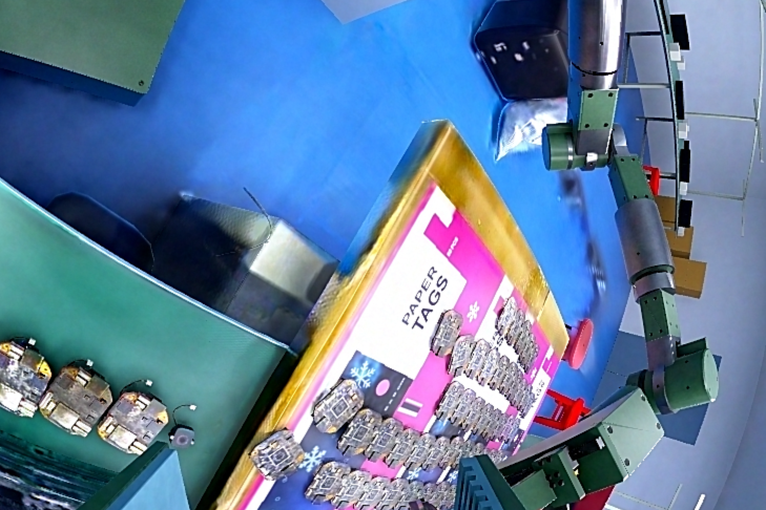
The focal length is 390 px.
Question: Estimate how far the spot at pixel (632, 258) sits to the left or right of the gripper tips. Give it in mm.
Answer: 314 right

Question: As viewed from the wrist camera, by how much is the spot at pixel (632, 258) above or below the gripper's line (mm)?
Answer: 41 up

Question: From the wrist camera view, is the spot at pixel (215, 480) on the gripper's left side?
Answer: Yes.

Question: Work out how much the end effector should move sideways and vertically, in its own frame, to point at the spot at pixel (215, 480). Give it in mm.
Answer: 134 left and 176 down

